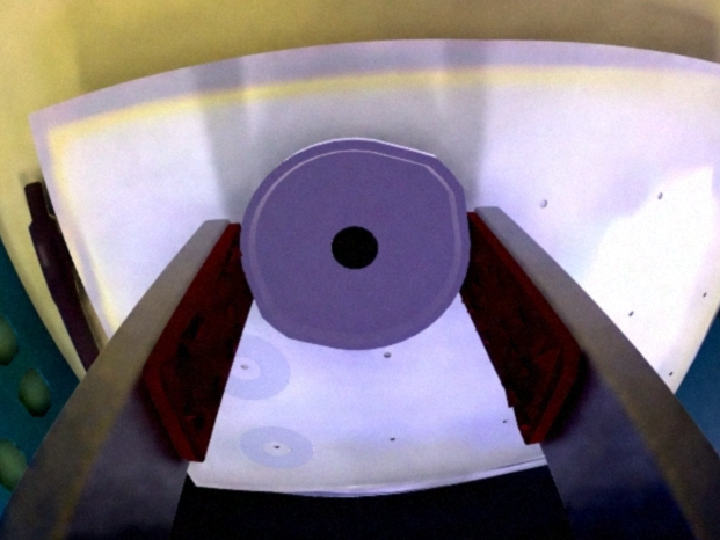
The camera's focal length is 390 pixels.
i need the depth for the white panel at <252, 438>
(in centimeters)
12.3
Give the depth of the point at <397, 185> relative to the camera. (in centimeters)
6.5
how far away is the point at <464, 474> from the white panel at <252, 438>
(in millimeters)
90
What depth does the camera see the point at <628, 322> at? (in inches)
4.3
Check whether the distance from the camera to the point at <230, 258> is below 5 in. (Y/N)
Y
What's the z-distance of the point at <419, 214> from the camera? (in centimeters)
6.7
